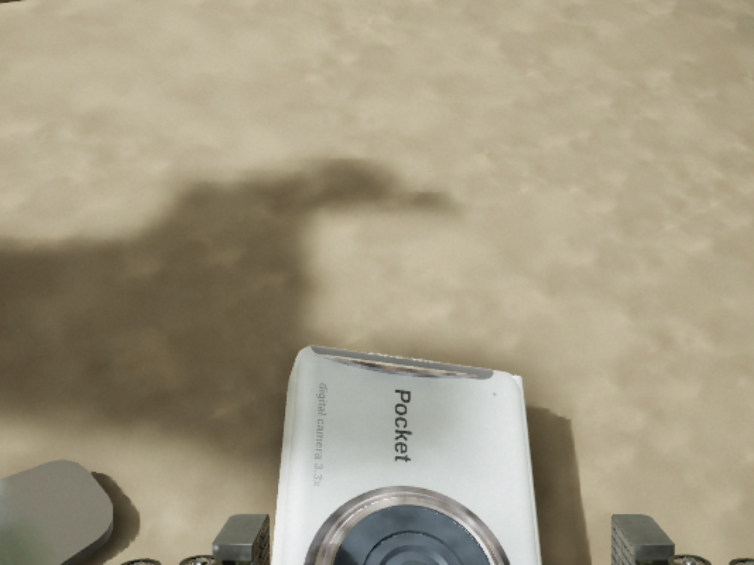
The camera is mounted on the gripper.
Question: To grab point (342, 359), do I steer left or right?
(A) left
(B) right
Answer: (A) left

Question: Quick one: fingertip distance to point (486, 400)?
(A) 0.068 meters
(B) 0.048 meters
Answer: (A) 0.068 meters

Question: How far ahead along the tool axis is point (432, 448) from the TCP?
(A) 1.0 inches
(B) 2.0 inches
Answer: (B) 2.0 inches

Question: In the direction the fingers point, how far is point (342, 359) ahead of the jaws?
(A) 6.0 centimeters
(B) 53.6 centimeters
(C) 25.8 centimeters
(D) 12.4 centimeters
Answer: (A) 6.0 centimeters

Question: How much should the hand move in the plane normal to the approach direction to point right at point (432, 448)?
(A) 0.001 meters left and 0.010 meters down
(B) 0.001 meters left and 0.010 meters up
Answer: (B) 0.001 meters left and 0.010 meters up

